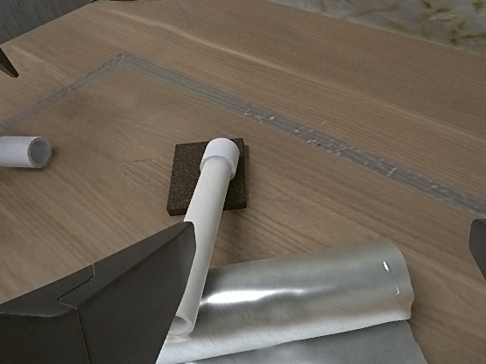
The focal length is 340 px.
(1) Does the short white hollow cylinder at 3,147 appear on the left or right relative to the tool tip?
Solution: left
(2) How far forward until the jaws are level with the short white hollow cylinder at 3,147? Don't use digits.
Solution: two hundred thirty-seven millimetres
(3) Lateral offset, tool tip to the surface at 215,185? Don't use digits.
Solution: seventy-five millimetres left
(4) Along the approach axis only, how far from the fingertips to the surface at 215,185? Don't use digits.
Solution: one hundred sixty-five millimetres
